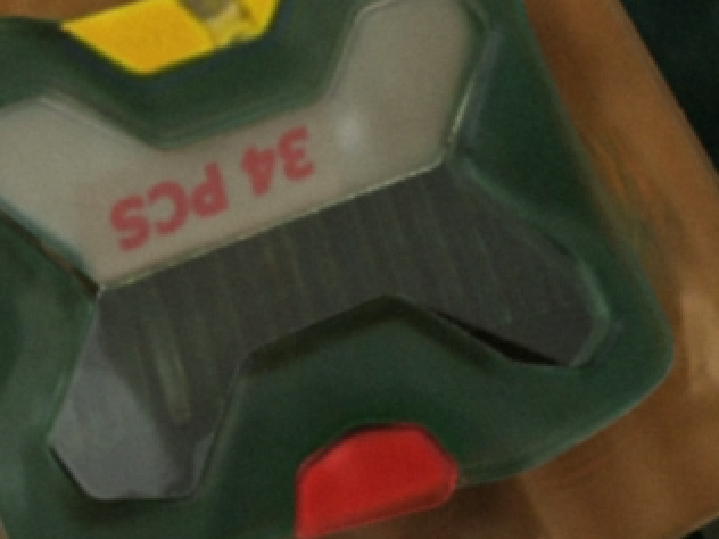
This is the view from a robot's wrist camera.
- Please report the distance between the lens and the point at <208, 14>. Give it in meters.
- 0.28 m
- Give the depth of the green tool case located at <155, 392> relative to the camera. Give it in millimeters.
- 270 mm
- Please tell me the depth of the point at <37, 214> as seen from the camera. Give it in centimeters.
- 27 cm
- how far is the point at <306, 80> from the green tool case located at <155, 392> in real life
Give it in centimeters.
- 9 cm
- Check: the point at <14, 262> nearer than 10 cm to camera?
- no
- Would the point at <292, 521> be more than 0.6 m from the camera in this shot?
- no
